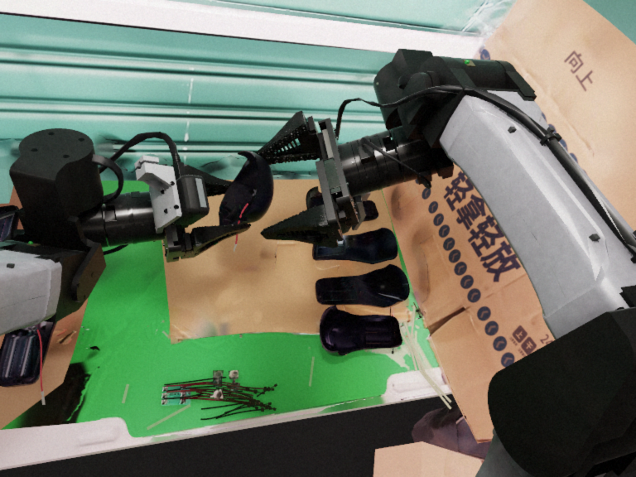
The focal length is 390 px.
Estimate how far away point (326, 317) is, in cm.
58.2
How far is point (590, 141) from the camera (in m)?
0.413
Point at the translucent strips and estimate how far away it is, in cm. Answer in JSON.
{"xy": [415, 353], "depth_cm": 61.3}
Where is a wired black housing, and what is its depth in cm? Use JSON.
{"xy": [247, 204], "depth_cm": 46.4}
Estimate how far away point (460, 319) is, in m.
0.581
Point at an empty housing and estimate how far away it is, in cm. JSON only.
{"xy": [367, 333], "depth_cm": 59.6}
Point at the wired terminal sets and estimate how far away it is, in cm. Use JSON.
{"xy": [183, 393], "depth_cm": 51.0}
